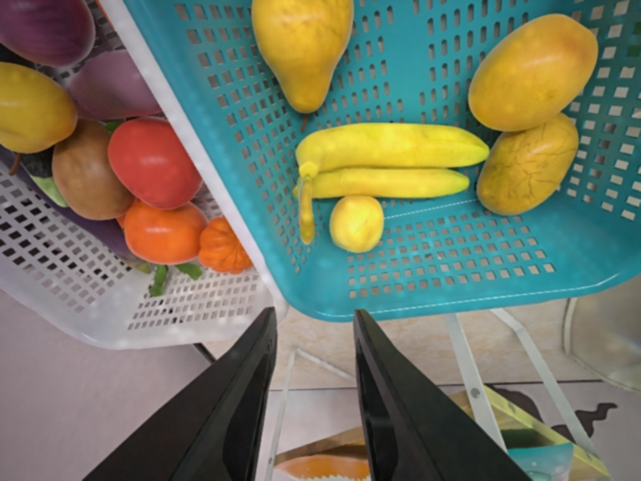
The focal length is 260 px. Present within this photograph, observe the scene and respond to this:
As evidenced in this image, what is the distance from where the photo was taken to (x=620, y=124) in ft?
0.532

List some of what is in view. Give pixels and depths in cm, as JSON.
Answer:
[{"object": "yellow lemon", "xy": [356, 230], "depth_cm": 23.1}, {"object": "yellow orange fruit", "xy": [314, 39], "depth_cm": 15.3}, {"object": "teal plastic basket", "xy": [588, 255], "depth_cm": 19.7}, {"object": "yellow bananas", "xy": [417, 167], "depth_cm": 23.2}, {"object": "white plastic basket", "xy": [114, 306], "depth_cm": 32.0}]

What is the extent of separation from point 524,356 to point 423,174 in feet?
1.262

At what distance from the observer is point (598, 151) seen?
7.05 inches

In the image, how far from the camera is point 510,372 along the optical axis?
0.444m

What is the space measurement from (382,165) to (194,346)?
558 millimetres

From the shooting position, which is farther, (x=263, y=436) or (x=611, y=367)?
(x=263, y=436)

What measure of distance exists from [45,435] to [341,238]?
1.413 feet

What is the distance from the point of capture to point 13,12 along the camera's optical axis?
0.147 m

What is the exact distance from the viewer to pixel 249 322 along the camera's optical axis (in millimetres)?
258

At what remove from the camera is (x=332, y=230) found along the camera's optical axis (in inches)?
9.61

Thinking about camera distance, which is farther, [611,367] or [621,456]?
[621,456]

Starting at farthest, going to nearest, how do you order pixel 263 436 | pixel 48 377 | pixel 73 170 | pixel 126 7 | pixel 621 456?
pixel 263 436
pixel 621 456
pixel 48 377
pixel 73 170
pixel 126 7

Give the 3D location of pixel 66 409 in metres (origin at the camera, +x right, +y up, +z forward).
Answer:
(-0.329, -0.219, 0.339)

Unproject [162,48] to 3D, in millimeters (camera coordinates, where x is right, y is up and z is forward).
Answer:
(-76, 92, 125)

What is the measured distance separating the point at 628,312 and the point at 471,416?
0.285 m

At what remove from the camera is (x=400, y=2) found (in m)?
0.183

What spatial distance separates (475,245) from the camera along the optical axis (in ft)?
0.772
